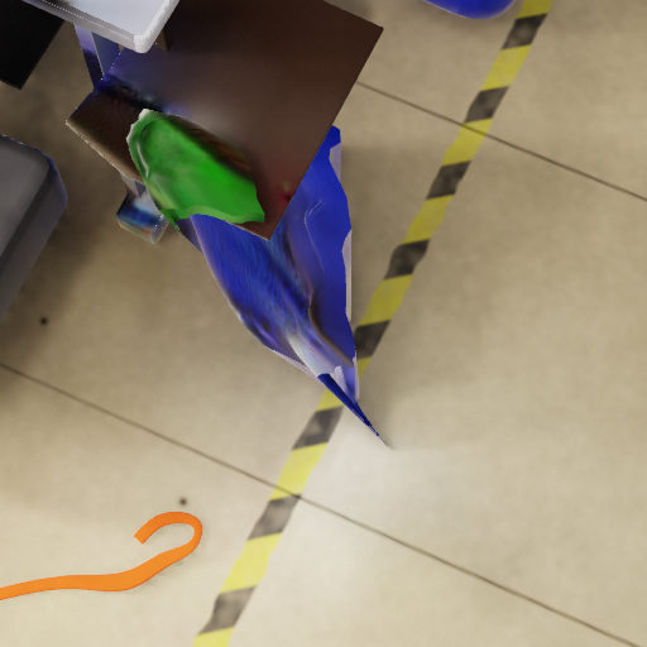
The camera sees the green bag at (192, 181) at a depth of 1.80 meters.
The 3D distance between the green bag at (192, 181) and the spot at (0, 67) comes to 0.89 meters.
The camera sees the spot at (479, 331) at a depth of 2.46 meters.
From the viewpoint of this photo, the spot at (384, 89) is 2.61 meters away.
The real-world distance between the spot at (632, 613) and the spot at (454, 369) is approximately 0.53 meters.
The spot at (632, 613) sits 2.31 meters from the camera.
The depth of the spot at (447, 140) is 2.58 meters.
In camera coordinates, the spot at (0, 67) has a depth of 2.52 meters.
